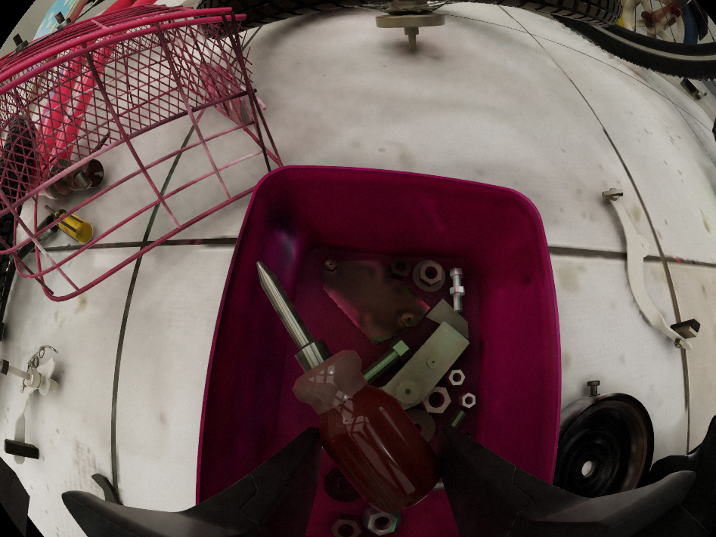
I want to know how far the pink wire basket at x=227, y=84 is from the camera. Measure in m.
Roughly 0.223 meters.
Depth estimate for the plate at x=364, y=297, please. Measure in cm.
17.6 centimeters.
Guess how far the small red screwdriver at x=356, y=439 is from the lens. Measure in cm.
Roughly 7.2 centimeters.
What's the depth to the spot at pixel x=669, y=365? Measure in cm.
14.8 centimeters or so.
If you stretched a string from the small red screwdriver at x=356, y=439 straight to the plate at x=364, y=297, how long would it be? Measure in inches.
Estimated: 4.3 inches.
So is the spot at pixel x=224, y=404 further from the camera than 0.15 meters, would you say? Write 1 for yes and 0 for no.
0
